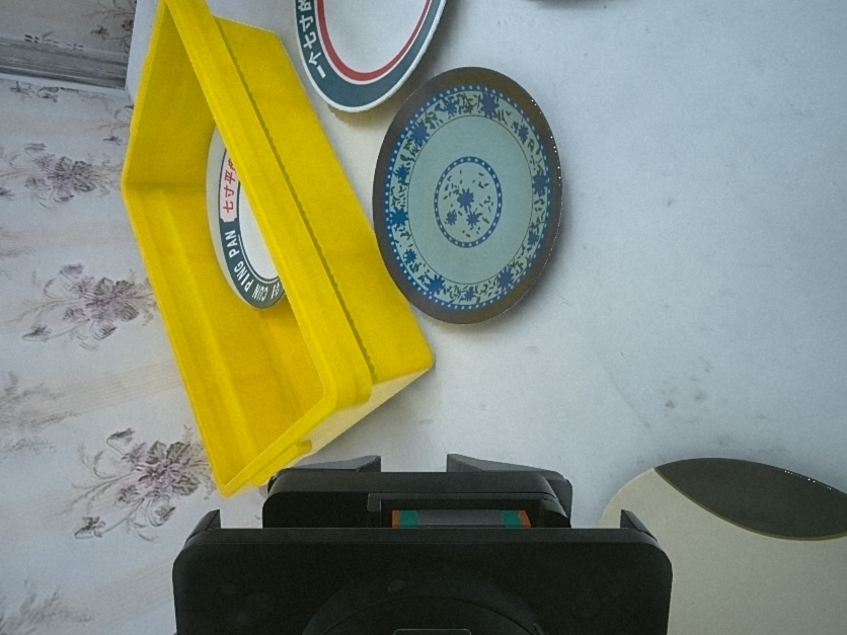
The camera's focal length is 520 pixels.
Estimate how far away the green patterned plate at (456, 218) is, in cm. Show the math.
True size ≈ 15.1 cm
Edges: (467, 66), (467, 323)
Apparent size = 323 - 66 = 257 px
Depth = focal length × true size / apparent size = 520 × 15.1 / 257 = 30.6 cm
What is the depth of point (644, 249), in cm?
25.6
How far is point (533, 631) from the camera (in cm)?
9.7
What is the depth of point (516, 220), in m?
0.303
